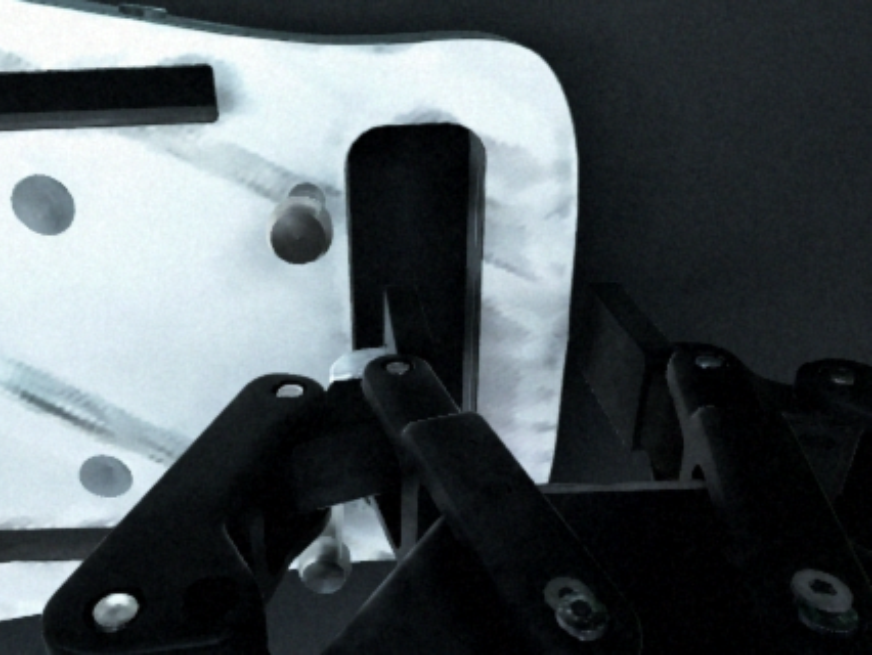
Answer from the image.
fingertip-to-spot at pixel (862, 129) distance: 92 millimetres.
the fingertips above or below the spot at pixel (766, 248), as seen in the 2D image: Below.
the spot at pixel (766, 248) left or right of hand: Right.
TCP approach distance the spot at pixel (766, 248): 13 millimetres.
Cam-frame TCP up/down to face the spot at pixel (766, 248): Up.
